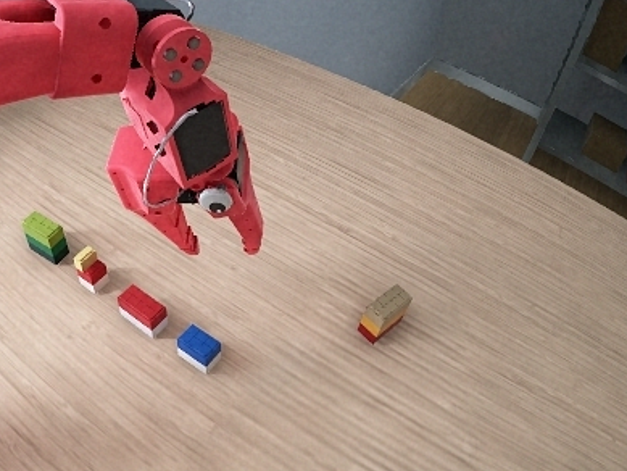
What depth does the camera see the surface at (590, 452) at?
a. 16 cm
b. 31 cm
c. 60 cm
d. 113 cm
-> b. 31 cm
Is distance camera to the surface at (582, 315) smaller than 24 cm?
a. Yes
b. No
-> b. No
What's the distance from my viewpoint to the surface at (526, 186)?
a. 37 cm
b. 52 cm
-> b. 52 cm
From the camera, how far is the surface at (405, 83)?
a. 290 cm
b. 206 cm
-> b. 206 cm
What distance is the surface at (347, 465) from the camera at?
a. 19 cm
b. 29 cm
-> b. 29 cm
